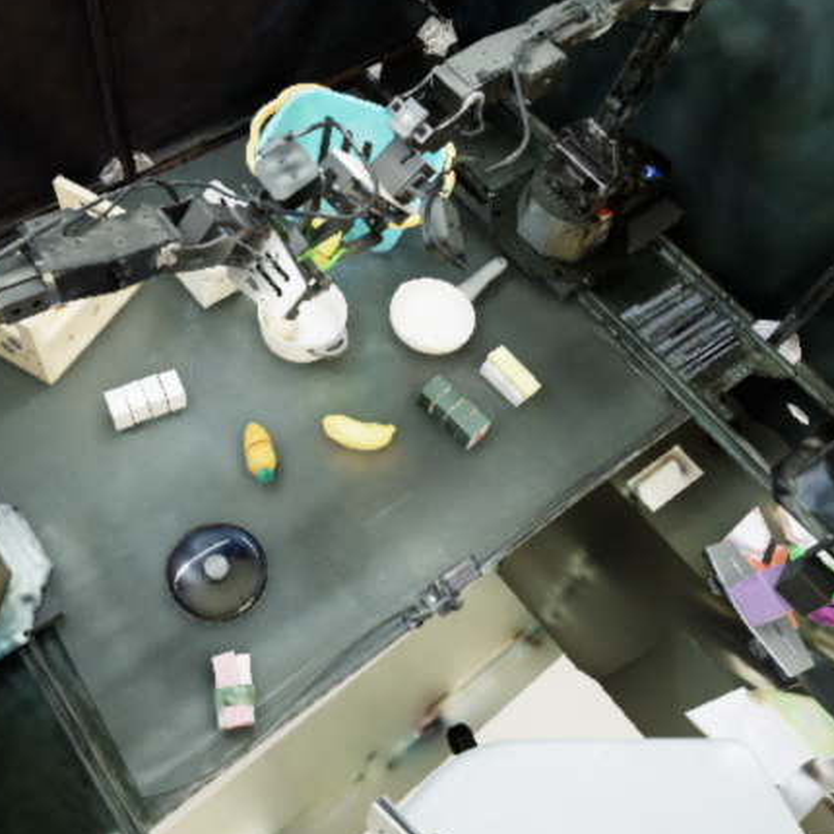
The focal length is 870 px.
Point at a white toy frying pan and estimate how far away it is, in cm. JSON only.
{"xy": [450, 313], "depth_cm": 121.3}
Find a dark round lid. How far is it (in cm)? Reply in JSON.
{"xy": [206, 577], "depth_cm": 98.8}
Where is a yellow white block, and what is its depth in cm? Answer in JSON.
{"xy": [513, 365], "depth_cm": 114.5}
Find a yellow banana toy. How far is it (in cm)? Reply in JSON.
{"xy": [379, 433], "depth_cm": 107.9}
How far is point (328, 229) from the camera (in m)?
0.83
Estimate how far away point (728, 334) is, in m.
1.25
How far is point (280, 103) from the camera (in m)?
1.21
